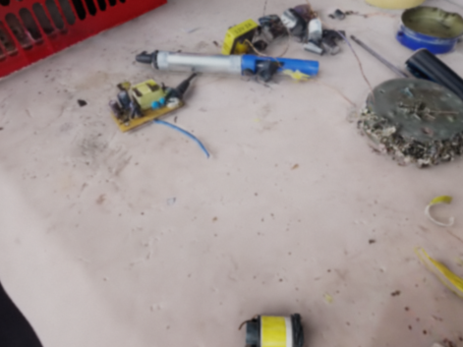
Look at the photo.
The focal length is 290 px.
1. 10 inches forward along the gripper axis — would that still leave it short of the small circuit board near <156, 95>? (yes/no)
no
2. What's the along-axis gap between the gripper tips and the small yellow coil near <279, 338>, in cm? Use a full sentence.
The approach depth from the fingertips to the small yellow coil near <279, 338> is about 3.9 centimeters.
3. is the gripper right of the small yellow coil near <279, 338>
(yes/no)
no
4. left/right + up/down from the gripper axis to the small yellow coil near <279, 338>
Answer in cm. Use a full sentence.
Move the gripper 2.8 centimeters to the right and 2.9 centimeters down.
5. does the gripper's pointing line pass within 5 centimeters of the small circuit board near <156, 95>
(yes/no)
no
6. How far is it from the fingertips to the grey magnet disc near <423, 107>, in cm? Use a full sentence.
The distance from the fingertips to the grey magnet disc near <423, 107> is 22.3 centimeters.
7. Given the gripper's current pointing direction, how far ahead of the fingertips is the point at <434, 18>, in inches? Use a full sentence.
Only counting the approach direction, the point at <434, 18> is forward of the fingertip plane by 10.1 inches.
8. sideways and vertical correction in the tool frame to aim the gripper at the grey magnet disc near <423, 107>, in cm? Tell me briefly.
Go 15.0 centimeters to the right and 9.3 centimeters up.
